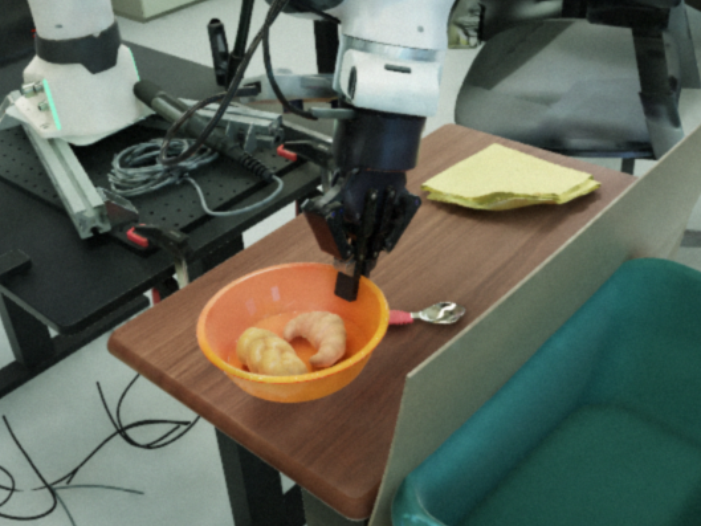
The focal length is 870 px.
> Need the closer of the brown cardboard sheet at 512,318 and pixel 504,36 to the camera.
the brown cardboard sheet at 512,318
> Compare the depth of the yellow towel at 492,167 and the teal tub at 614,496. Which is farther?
the yellow towel
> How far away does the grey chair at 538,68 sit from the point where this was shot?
192.3cm
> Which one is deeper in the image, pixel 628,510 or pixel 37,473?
pixel 37,473
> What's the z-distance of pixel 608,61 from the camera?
190.2cm
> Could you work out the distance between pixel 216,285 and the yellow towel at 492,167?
38.2cm
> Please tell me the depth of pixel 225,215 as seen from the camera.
107.6cm
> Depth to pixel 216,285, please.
94.4cm
